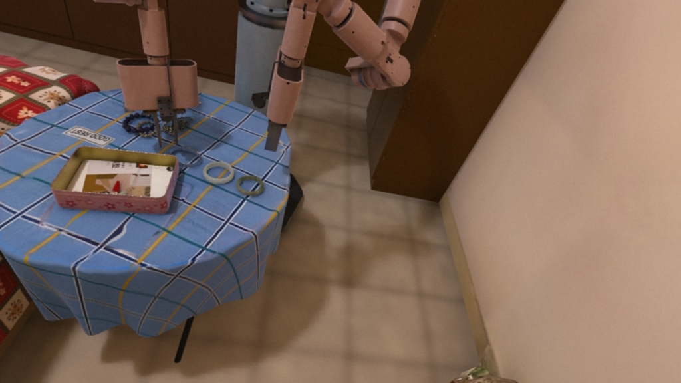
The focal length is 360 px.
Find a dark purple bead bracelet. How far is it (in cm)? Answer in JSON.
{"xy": [137, 115], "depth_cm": 95.3}
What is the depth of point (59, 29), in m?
2.090
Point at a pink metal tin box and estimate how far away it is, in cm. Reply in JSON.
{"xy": [136, 157], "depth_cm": 83.5}
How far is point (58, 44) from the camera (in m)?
2.168
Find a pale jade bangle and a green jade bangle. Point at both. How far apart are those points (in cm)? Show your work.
Pale jade bangle: at (224, 165), depth ~ 90.6 cm
Green jade bangle: at (261, 189), depth ~ 87.3 cm
Difference in the image plane ~ 11.6 cm
Depth difference = 90.6 - 87.3 = 3.3 cm
Distance = sqrt(difference in the image plane**2 + depth difference**2) = sqrt(11.6**2 + 3.3**2) = 12.1 cm
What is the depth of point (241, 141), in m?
1.002
